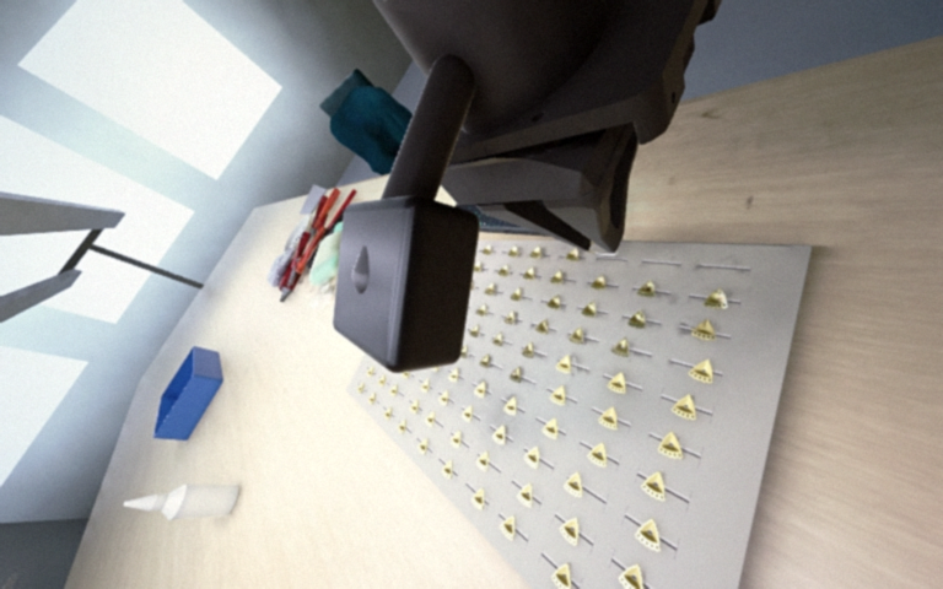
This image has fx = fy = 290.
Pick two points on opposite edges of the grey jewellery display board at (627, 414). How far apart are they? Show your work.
Real size ≈ 27.6 cm
Edge pixels: (363, 409), (775, 418)
Size in the image = √((775 - 363)² + (418 - 409)²) = 412 px
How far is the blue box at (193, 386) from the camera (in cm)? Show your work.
Real size ≈ 22.9 cm
Edge pixels: (161, 439), (215, 351)
Size in the image = √((215 - 161)² + (439 - 351)²) = 103 px
Depth = focal length · real size / size in the image = 290 · 22.9 / 103 = 64.5 cm
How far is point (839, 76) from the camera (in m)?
0.168
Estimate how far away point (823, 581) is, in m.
0.103
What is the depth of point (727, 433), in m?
0.124
